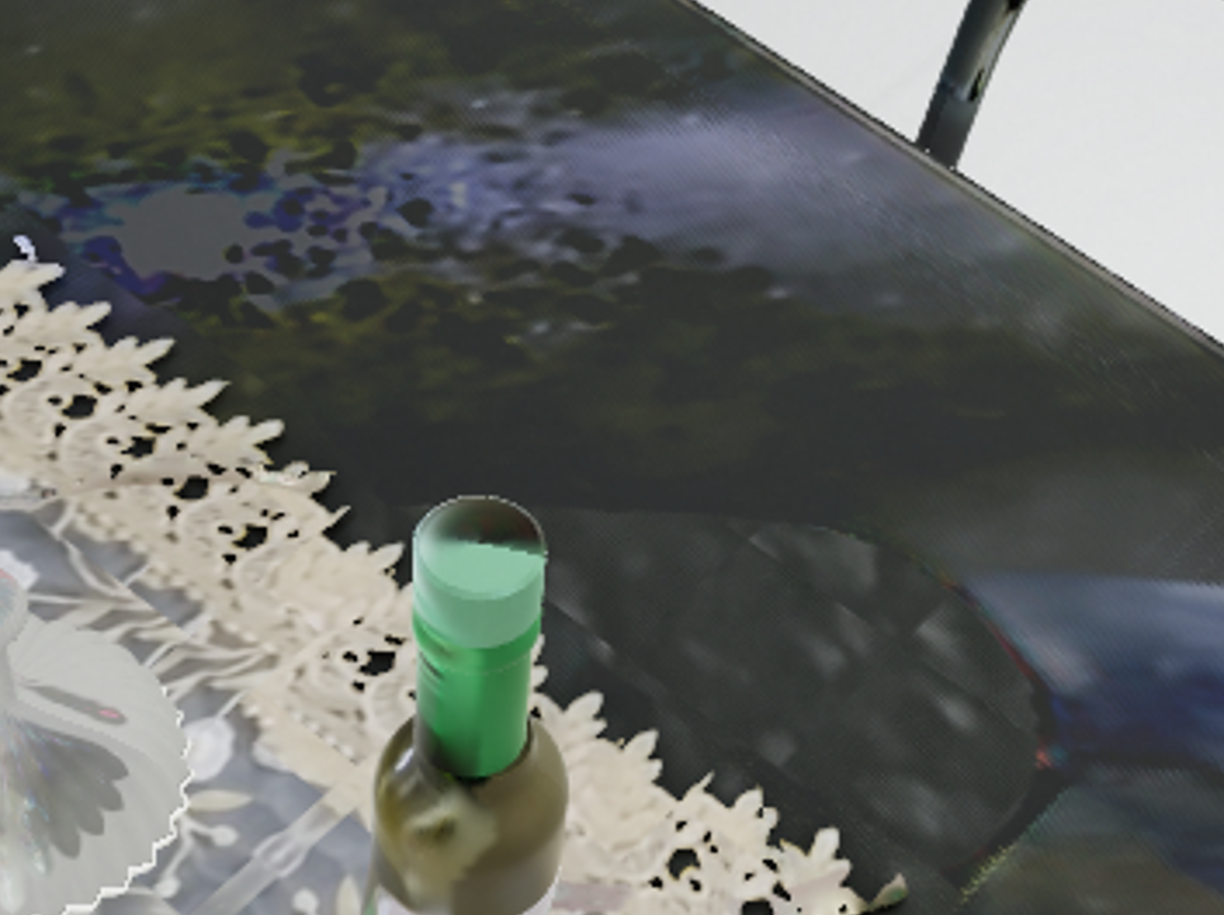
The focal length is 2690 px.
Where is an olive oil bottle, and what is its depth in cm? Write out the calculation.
Pixel: (452, 864)
Edge pixels: (371, 831), (560, 850)
Span in the image = sqrt((560 - 371)^2 + (850 - 831)^2) = 190 px
Actual span: about 5.1 cm
Depth = focal length * actual span / span in the image = 2690 * 5.1 / 190 = 72.2 cm
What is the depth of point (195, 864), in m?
0.831
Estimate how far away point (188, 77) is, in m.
1.045
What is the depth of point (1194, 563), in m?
0.960
